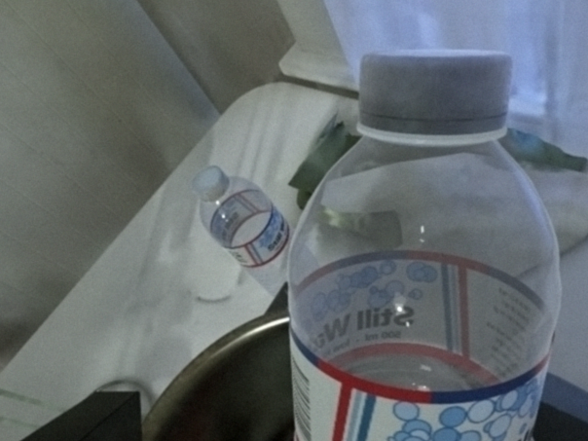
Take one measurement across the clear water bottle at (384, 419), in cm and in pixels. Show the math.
Real size ≈ 5.5 cm
Edges: (295, 417), (534, 423)
Size in the image = √((534 - 295)² + (423 - 417)²) = 239 px
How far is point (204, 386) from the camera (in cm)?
19.9
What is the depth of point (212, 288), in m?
0.592
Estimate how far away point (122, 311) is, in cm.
62.5
